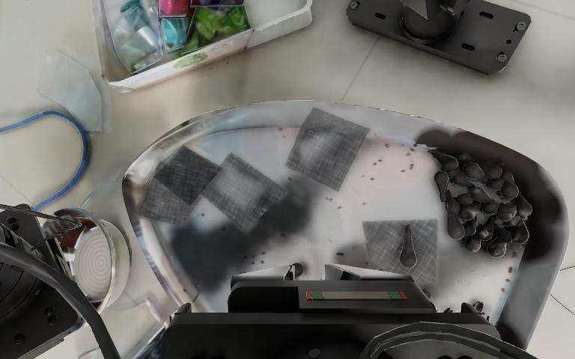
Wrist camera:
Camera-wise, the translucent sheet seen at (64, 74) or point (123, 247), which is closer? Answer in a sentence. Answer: Out of the translucent sheet seen at (64, 74) and point (123, 247), closest to the camera is point (123, 247).
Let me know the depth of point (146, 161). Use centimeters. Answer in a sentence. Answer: Seen from the camera, point (146, 161) lies at a depth of 33.1 centimetres.
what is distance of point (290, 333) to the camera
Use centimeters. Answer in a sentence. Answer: Point (290, 333) appears at a camera distance of 10.1 centimetres.
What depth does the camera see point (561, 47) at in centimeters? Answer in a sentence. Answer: The distance from the camera to point (561, 47) is 37.5 centimetres.
